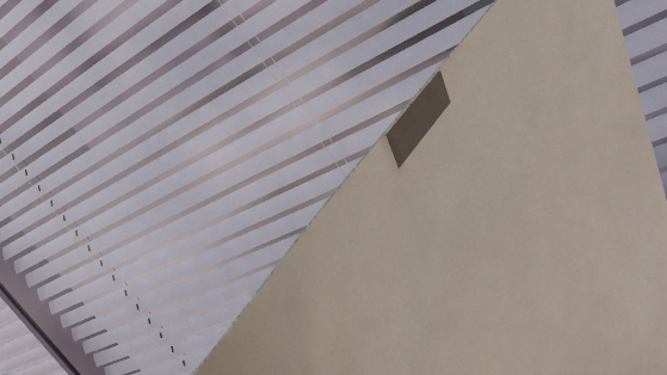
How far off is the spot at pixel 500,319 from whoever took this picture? Around 319 mm.
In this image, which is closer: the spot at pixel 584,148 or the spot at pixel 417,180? The spot at pixel 417,180 sits closer.
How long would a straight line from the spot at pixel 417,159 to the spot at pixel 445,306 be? Looks like 45 mm.
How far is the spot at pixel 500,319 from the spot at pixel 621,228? It comes to 115 mm.
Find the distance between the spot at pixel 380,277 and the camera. I'd say 261 mm.
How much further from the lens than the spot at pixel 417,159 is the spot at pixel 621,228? I'd say 130 mm.
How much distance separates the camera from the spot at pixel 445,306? It's roughly 290 mm from the lens.
